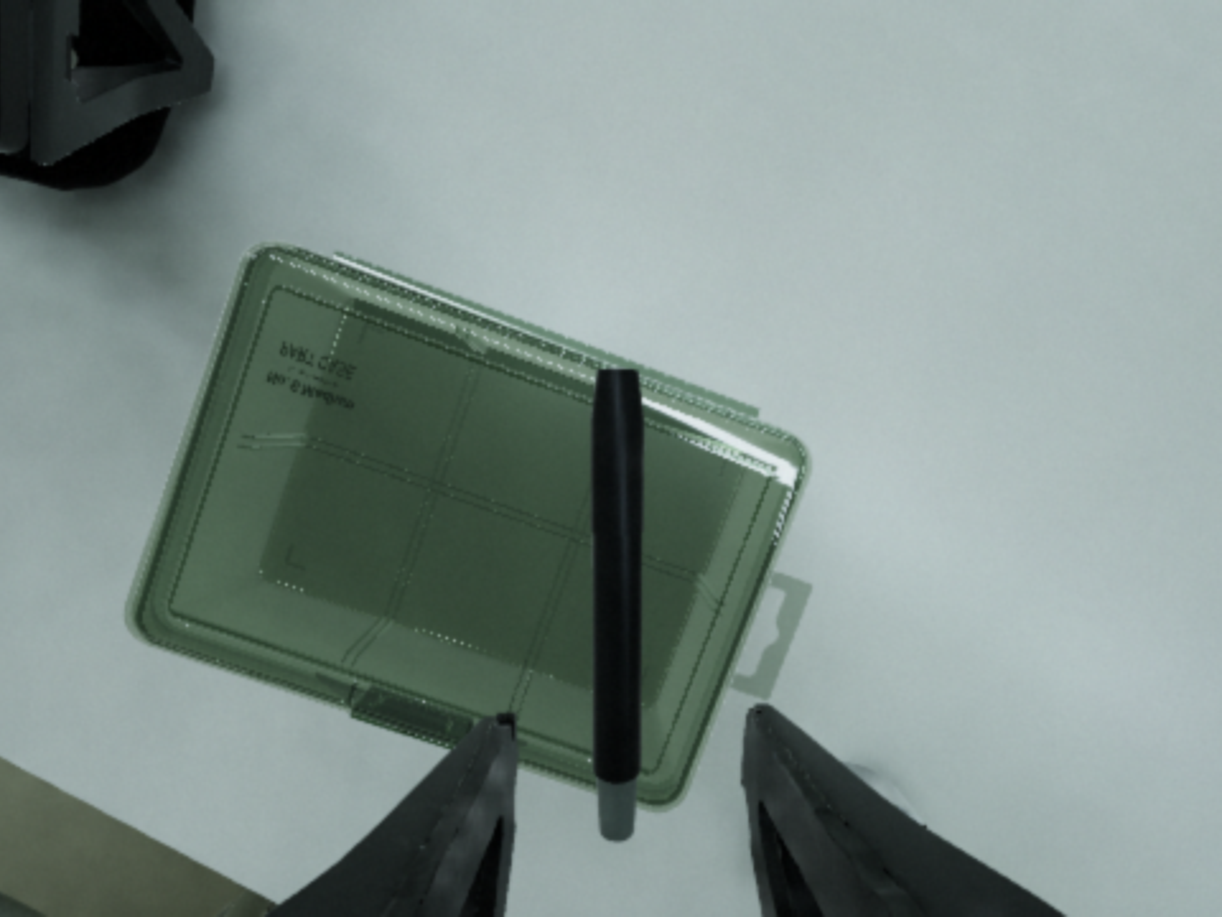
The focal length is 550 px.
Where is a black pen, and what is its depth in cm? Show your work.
Location: (625, 477)
Edges: (617, 366), (617, 783)
Size in the image = 783 − 366 = 417 px
Actual size ≈ 10.5 cm
Distance = focal length × actual size ÷ size in the image = 550 × 10.5 ÷ 417 = 13.8 cm
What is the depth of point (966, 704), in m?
0.217
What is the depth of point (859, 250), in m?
0.203
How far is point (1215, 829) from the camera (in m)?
0.225
